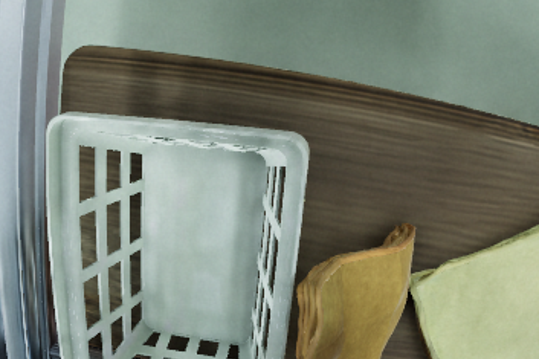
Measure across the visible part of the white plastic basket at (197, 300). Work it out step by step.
Physical size ≈ 10.4 cm
Opposite edges: (50, 269), (292, 293)
Apparent size = √((292 − 50)² + (293 − 269)²) = 243 px
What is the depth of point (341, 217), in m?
0.245
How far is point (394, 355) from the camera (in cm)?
26.2
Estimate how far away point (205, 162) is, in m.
0.246
